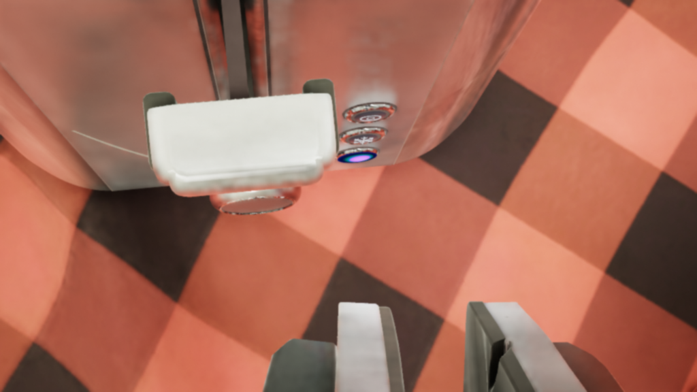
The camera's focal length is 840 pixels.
1. Estimate the camera's range to the surface at (410, 53). (in mm) Just the number.
164
2. what's the gap in depth from the surface at (483, 322) to the surface at (68, 35)
(in mm) Just the number.
45
3. How far does the camera sit from the surface at (271, 288) in mm? Just the number.
268
4. How far away from the viewer does the surface at (690, 274) sit in mm? Just the number.
280
5. How far away from the viewer does the surface at (160, 241) sit in mm? Just the number.
260
6. What's the range from the camera to the surface at (553, 15) in mm? Just the number.
280
